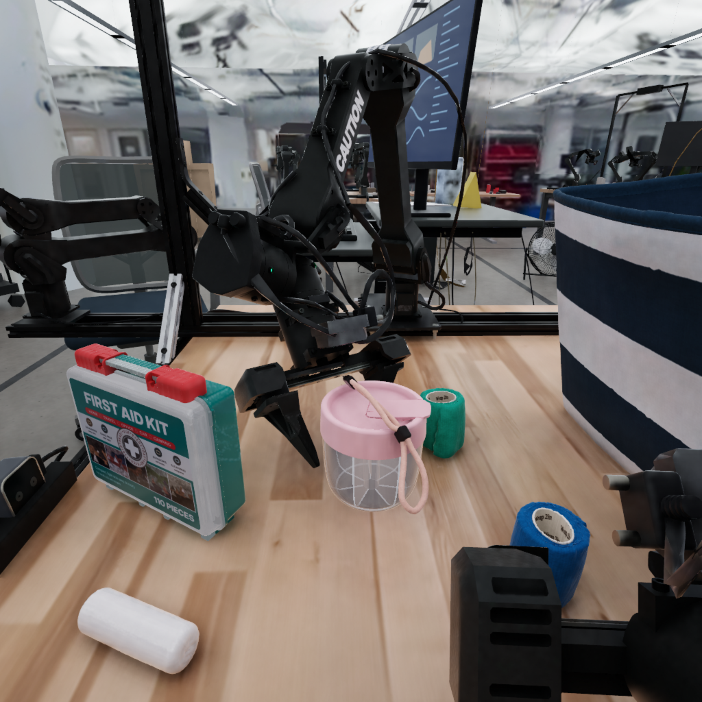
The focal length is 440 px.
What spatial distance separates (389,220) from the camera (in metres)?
0.680

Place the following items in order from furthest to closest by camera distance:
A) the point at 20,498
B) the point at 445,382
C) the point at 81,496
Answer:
1. the point at 445,382
2. the point at 81,496
3. the point at 20,498

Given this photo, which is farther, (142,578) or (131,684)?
(142,578)

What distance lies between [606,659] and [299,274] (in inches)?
14.65

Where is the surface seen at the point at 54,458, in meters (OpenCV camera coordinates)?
(-1.203, 0.435, 1.799)

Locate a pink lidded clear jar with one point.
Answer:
[378, 421]

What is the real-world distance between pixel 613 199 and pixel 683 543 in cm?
44.7

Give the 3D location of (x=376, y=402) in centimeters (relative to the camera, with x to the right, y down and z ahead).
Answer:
(2.0, 4.0, 34.4)

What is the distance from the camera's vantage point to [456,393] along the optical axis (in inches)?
18.20

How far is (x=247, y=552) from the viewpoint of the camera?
341mm

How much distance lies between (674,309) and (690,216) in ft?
0.219

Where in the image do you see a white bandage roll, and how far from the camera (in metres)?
[116, 620], 0.263 metres

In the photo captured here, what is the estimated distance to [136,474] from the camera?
0.356 m

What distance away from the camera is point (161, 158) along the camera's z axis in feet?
2.145

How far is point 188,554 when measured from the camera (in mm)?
338

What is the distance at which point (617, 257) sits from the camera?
0.346 meters

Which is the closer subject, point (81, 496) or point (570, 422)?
point (81, 496)

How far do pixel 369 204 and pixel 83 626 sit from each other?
155.5 centimetres

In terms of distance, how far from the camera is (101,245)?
2.570 ft
